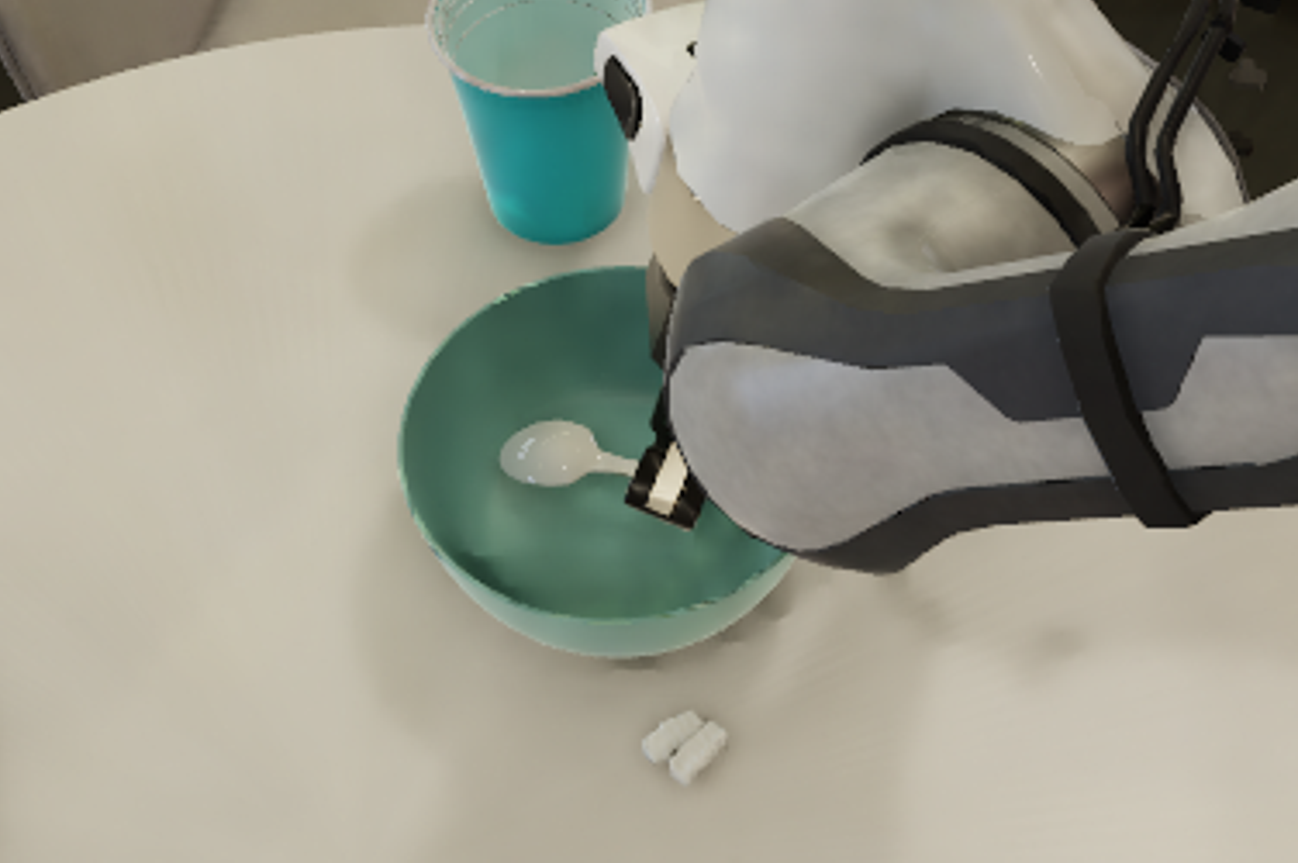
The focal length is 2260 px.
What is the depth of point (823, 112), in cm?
64.7
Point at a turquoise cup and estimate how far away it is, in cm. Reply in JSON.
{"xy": [502, 1], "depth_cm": 100.1}
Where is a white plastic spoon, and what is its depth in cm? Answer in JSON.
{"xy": [547, 460], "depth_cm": 92.1}
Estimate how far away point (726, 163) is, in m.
0.692
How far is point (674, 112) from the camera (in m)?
0.720
